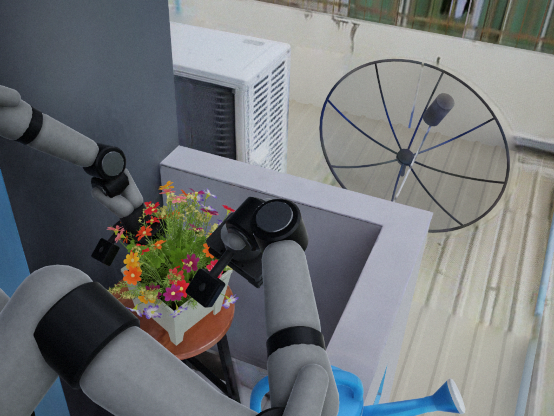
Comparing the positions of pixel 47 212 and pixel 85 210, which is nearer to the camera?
pixel 47 212

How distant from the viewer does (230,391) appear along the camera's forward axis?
162.8 centimetres

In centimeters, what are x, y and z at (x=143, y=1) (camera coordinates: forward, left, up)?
(141.6, 30.5, 47.1)

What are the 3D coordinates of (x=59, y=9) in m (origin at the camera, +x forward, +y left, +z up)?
(1.170, 0.410, 0.374)

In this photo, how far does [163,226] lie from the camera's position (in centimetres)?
122.6

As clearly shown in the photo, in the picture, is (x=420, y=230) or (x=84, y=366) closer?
(x=84, y=366)

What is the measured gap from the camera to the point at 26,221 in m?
1.241

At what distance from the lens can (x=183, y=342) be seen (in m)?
1.343

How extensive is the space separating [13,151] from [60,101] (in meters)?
0.151

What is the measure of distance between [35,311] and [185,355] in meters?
0.776

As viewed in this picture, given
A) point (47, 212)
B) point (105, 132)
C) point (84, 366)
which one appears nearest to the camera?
point (84, 366)

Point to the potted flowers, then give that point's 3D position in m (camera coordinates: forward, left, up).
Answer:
(164,271), at (1.248, 0.226, -0.128)

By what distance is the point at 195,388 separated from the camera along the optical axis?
57.6cm

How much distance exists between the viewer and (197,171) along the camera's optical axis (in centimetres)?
165.9

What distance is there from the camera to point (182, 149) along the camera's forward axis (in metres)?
1.743

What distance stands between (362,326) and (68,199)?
683 mm

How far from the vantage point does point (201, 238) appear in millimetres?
1228

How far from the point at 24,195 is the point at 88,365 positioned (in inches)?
29.18
